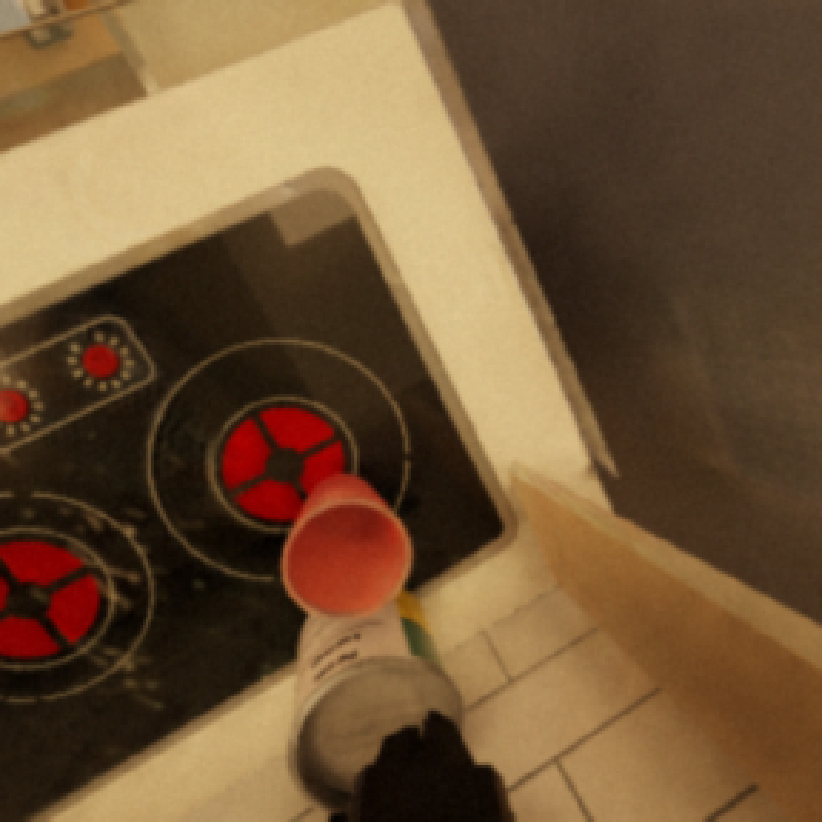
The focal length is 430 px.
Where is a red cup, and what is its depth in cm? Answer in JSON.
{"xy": [321, 563], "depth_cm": 17.2}
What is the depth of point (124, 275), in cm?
16.6
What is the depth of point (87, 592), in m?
0.180
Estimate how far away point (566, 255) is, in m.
0.396
